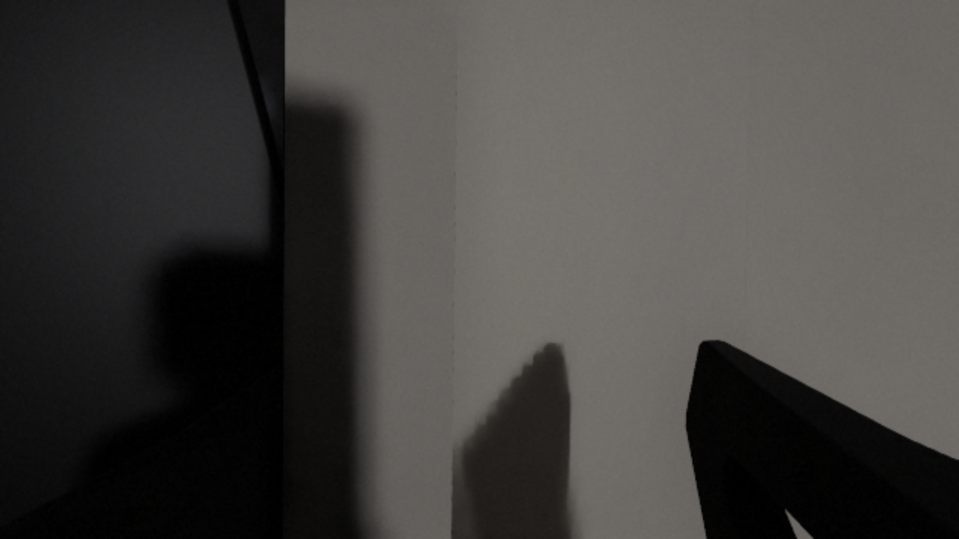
Between the point at column 182, row 354 and the point at column 607, row 163, the end-of-arm tool is nearest to the point at column 607, row 163.
For the arm to point straight at the point at column 853, row 393, its up/down shift in the gripper's own frame is 0.044 m down.
To be level with the point at column 853, row 393, the gripper must still advance 0.049 m.
Aligning the TCP with the point at column 853, row 393 requires a shift to the right.
